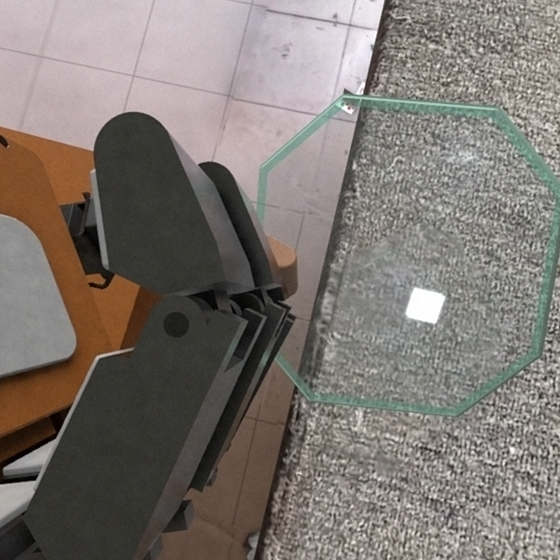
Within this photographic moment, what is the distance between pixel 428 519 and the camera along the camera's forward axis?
0.165 metres

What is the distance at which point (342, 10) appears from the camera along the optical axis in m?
1.161

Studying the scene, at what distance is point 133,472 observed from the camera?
6.3 centimetres

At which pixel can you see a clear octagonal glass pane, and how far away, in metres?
[442,211], 0.158 metres

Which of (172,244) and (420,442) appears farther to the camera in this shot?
(420,442)

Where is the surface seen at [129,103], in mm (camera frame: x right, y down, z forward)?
(-457, -521, 1164)

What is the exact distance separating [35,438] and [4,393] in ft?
0.079

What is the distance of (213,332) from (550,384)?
20.5 cm

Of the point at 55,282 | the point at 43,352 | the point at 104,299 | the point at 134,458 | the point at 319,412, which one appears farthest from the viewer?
the point at 104,299

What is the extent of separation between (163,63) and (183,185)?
4.340ft

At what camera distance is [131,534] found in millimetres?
62

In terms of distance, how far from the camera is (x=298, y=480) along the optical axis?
17.6cm

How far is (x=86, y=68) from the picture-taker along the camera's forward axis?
1204mm

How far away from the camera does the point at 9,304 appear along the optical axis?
5.10 inches

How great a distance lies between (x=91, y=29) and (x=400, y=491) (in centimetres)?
152.8

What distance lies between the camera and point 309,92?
111.5cm

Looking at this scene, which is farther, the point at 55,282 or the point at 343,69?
the point at 343,69

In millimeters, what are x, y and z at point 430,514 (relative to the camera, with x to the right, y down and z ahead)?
(83, 131, 166)
